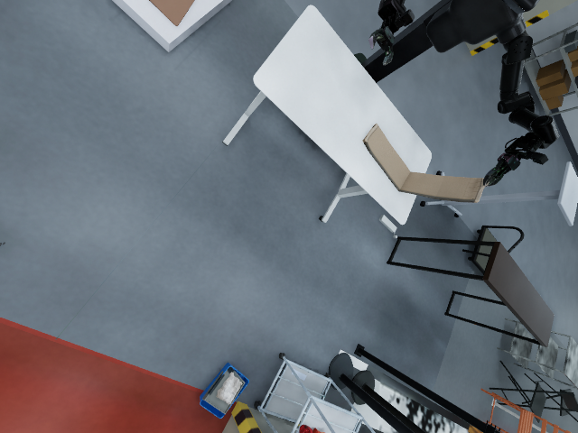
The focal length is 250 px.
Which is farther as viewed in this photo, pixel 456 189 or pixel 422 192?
pixel 422 192

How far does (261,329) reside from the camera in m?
1.925

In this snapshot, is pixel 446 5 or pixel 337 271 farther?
pixel 337 271

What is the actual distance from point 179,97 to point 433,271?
242.8 cm

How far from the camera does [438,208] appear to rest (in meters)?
3.064

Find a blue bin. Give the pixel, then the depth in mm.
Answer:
(228, 378), 1706 mm

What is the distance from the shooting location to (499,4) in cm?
106.5

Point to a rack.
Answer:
(299, 400)

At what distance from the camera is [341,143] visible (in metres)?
1.322

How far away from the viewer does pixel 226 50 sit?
1.838 meters

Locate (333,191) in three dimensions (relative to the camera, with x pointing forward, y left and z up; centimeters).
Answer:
(229.1, -41.4, 23.0)

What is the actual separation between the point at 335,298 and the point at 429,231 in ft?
5.076

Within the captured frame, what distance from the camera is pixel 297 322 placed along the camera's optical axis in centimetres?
207.9

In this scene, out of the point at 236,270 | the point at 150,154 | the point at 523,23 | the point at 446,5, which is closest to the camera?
the point at 523,23

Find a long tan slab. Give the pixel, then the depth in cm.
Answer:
(459, 191), 134.0 cm

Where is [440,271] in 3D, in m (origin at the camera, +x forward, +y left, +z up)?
(2.103, -1.288, -0.473)

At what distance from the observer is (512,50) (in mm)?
1160

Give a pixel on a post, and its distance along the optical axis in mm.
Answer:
(344, 378), 2181 mm

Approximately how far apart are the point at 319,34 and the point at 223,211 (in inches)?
48.20

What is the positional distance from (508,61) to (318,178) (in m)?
1.356

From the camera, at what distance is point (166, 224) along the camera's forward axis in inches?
64.00
